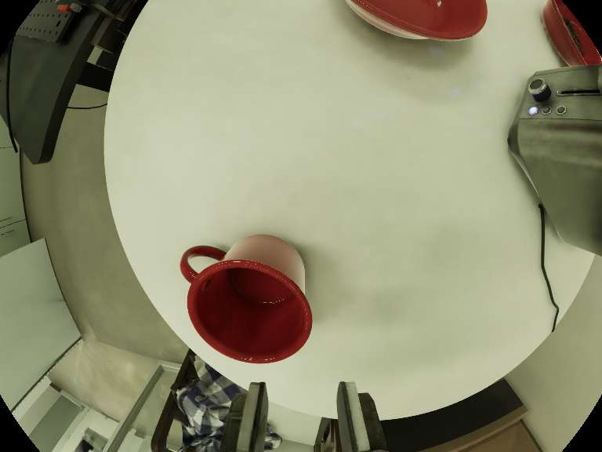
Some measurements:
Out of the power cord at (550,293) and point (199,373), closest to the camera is the power cord at (550,293).
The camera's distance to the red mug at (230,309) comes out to 207 mm.
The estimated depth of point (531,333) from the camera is 265 mm.
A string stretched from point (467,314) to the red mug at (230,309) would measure 293 mm.
